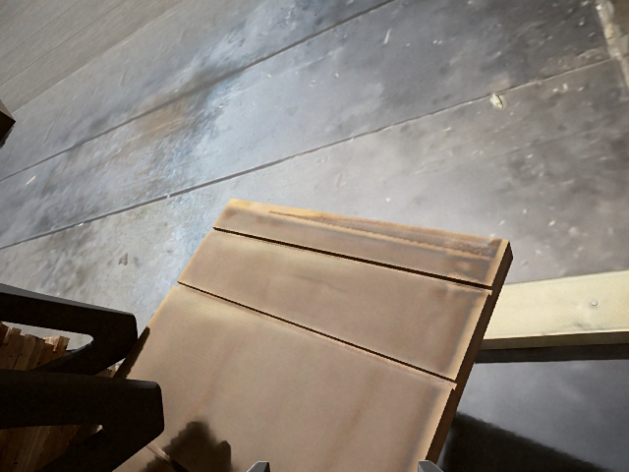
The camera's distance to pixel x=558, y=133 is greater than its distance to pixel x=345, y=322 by 14.9 centimetres.
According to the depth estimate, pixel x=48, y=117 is 86.4 centimetres from the camera.
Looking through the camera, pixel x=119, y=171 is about 59.4 centimetres away.
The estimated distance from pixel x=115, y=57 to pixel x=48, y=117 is 17.5 centimetres.
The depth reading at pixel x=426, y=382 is 11.6 centimetres.
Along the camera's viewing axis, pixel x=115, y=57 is 82.0 centimetres out.
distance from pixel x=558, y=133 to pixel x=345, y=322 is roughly 22.3 centimetres
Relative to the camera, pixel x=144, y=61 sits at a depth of 73.2 centimetres.
